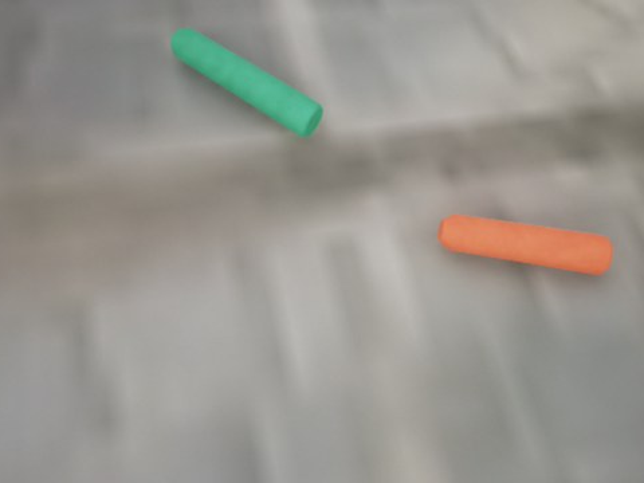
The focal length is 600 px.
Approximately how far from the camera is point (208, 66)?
6.13 inches

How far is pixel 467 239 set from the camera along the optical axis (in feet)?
0.455

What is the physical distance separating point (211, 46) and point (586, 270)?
0.356 ft

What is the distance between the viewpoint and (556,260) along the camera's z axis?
140 mm

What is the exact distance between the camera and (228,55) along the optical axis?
0.155 m

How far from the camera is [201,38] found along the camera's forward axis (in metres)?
0.157

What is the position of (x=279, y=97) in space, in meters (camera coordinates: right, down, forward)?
(-0.011, -0.036, 0.151)

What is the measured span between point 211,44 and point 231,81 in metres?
0.011

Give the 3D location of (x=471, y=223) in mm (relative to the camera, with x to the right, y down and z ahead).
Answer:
(35, -4, 139)

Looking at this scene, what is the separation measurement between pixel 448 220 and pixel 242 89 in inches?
2.43

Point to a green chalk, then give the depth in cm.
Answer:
(234, 78), 15.4 cm

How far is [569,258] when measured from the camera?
0.140m

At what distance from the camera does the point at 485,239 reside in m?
0.139

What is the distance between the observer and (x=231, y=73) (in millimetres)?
154
